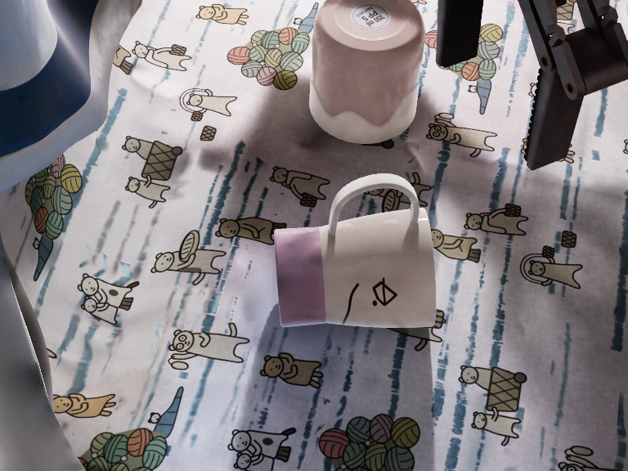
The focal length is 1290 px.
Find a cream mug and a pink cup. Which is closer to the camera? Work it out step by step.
Cream mug: at (346, 281), depth: about 83.4 cm
Pink cup: at (353, 44), depth: about 93.3 cm
Compare the depths: 83.4 < 93.3
Answer: cream mug
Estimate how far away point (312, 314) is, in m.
0.847
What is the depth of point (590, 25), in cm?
56.8
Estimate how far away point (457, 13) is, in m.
0.641
